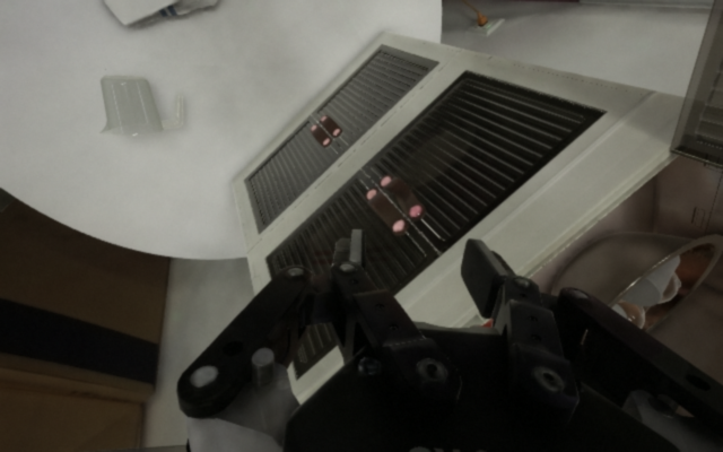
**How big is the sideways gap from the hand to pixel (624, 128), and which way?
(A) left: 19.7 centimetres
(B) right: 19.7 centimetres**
(B) right: 19.7 centimetres

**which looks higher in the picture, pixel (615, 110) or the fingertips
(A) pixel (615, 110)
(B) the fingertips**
(A) pixel (615, 110)

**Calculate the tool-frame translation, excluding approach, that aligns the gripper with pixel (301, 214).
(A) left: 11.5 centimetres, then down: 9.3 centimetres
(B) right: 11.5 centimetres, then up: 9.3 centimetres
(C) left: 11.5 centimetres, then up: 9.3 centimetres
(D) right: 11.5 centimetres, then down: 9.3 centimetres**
(A) left: 11.5 centimetres, then down: 9.3 centimetres

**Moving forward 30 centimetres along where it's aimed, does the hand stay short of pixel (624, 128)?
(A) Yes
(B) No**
(B) No

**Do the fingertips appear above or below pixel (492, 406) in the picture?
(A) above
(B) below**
(A) above

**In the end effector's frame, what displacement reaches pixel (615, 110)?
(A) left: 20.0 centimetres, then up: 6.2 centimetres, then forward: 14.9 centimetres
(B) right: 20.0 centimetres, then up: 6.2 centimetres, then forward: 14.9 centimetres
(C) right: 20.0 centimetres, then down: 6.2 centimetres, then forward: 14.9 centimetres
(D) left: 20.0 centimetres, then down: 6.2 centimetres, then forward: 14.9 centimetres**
(B) right: 20.0 centimetres, then up: 6.2 centimetres, then forward: 14.9 centimetres

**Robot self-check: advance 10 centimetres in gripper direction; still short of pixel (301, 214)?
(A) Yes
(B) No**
(A) Yes

